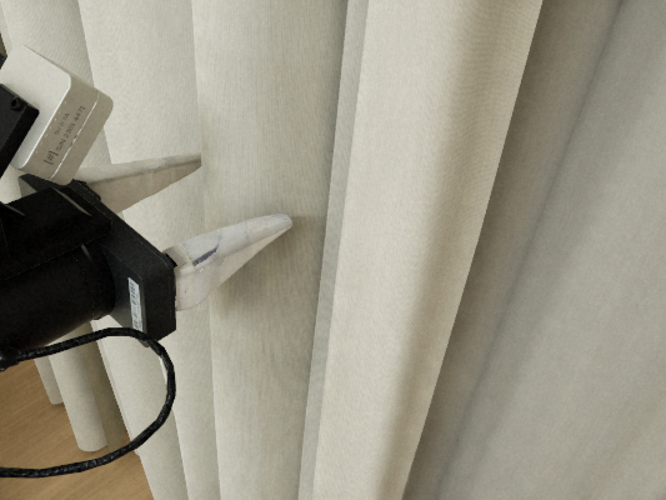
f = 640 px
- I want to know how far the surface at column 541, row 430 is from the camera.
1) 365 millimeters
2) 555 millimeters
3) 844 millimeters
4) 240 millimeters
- 2
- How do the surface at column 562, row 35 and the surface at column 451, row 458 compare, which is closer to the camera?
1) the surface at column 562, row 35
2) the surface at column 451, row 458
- 1
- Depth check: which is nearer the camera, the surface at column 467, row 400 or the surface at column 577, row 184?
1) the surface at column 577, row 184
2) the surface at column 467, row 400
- 1
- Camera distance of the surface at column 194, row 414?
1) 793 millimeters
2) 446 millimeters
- 1
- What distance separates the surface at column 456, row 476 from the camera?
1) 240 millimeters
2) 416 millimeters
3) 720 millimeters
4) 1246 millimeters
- 3
